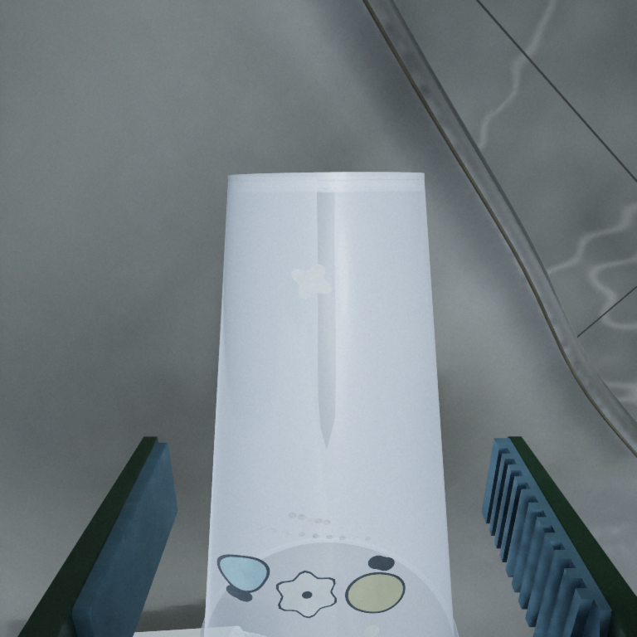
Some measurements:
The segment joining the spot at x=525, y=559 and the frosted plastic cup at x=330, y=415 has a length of 5.2 cm.
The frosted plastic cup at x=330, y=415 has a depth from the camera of 10.8 cm.
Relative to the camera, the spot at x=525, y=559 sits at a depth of 10.4 cm.
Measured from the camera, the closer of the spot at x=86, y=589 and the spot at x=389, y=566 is the spot at x=86, y=589.
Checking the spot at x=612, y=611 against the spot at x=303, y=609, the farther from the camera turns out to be the spot at x=303, y=609.
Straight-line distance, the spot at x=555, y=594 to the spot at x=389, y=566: 3.8 cm.
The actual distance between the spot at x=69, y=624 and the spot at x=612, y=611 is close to 8.8 cm.
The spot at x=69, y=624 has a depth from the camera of 7.9 cm.
